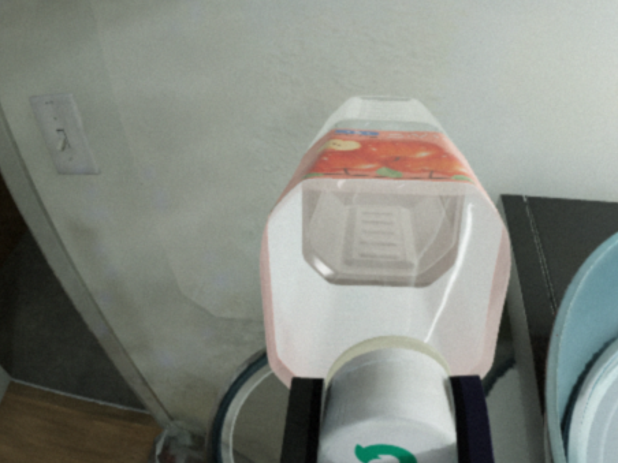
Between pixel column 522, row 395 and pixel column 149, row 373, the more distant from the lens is pixel column 149, row 373.
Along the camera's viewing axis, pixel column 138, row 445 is 143.5 centimetres out.
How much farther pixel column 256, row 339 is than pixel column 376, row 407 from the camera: 68.0 centimetres.
